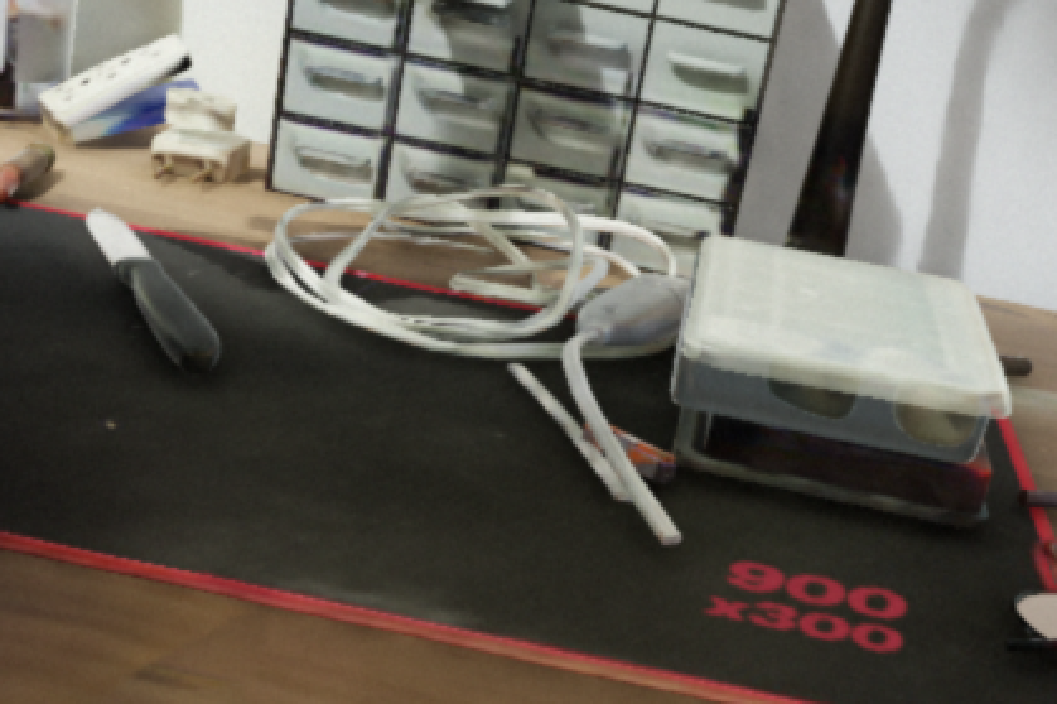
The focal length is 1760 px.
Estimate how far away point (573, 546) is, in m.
0.513
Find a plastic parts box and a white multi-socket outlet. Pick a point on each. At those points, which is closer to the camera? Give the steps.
Plastic parts box: pixel (881, 334), depth: about 60.7 cm
White multi-socket outlet: pixel (132, 94), depth: about 84.6 cm
Comparison: 60.7 < 84.6
Closer: plastic parts box
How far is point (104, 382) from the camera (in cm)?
56.4
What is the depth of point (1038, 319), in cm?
88.4
